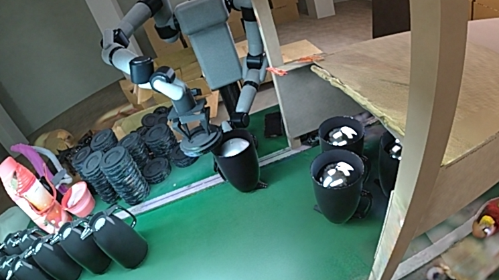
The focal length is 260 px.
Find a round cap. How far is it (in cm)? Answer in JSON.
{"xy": [205, 144], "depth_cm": 69.7}
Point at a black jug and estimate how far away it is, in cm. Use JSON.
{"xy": [340, 183], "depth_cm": 56.9}
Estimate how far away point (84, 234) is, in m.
0.665
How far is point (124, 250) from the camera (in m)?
0.716
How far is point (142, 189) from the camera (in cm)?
97.6
